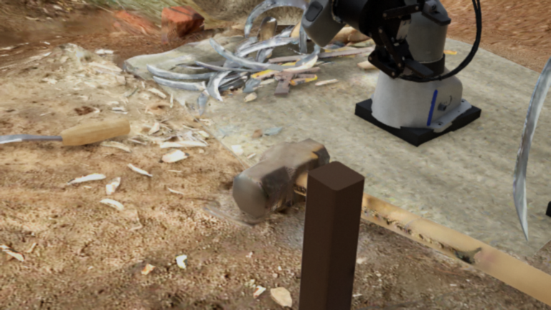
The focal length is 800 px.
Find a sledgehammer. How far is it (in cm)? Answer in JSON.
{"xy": [524, 279], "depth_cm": 114.6}
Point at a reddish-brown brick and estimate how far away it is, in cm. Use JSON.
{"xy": [184, 20], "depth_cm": 200.8}
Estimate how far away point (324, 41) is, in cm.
122.4
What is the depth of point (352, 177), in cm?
63.4
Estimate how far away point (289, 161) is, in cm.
133.3
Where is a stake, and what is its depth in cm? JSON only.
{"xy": [329, 266], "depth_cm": 65.0}
